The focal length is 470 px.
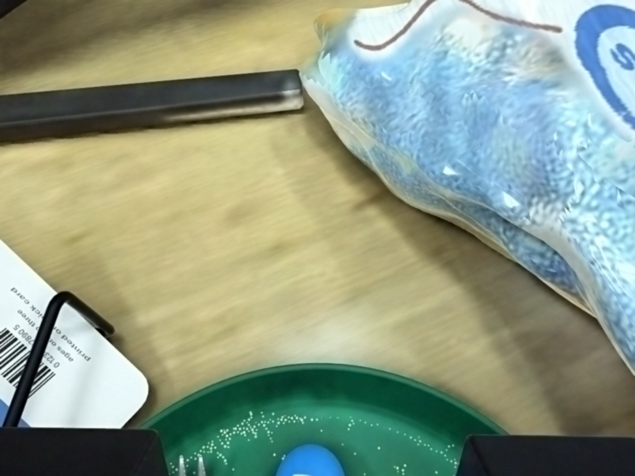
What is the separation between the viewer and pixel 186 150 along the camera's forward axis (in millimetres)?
231

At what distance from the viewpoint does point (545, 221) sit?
0.139 meters

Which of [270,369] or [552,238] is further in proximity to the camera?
[270,369]

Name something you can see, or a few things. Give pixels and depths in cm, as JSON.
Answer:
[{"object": "black wire rack", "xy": [93, 316], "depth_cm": 16.1}]

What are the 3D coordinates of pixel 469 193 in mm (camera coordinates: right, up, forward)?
(50, 14, 153)

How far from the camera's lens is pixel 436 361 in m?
0.179

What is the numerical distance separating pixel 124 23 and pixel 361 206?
0.605 feet

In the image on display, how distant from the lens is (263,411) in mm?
170

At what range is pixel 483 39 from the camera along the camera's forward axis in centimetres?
15.7

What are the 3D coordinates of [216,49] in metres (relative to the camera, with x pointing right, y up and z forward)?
(-0.057, 0.105, 0.263)

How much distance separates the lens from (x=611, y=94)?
0.126 m

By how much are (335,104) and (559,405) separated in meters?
0.141

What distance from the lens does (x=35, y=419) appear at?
0.498ft

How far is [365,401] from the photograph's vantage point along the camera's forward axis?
0.169 meters

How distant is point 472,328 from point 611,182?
78 millimetres

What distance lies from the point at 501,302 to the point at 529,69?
89mm

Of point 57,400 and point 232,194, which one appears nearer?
point 57,400
